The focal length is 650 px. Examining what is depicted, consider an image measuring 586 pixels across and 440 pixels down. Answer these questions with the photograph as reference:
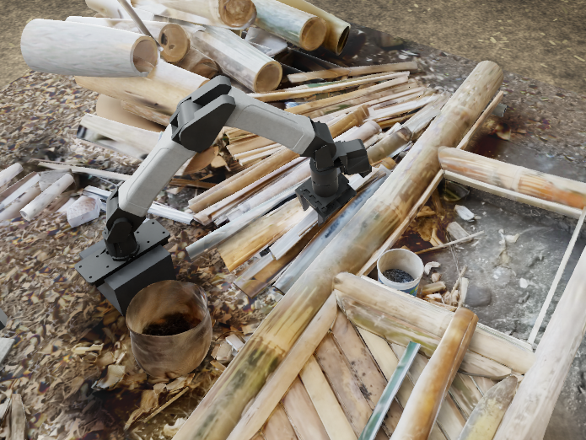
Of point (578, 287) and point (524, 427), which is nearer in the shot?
point (524, 427)

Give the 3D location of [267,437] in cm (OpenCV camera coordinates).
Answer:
(-4.3, 37.3, 112.4)

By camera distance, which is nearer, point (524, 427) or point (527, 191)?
point (524, 427)

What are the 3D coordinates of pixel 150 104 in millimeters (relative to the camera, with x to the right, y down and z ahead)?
(-349, -283, 1607)

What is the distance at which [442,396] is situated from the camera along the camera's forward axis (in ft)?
3.63

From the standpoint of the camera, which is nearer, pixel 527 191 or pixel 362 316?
pixel 362 316

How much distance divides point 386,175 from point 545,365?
617 millimetres

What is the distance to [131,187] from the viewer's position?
1.28 meters

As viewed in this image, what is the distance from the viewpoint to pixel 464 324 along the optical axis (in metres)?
1.20

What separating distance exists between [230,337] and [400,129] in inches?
27.46

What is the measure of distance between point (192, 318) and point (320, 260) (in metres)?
0.29

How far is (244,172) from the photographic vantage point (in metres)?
1.62

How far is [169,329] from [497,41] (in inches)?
59.93

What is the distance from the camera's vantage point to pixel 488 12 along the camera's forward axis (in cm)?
234.1

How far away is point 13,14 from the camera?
238.6 centimetres

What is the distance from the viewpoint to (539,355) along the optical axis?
45.95 inches

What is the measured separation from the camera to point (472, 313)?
1216 millimetres
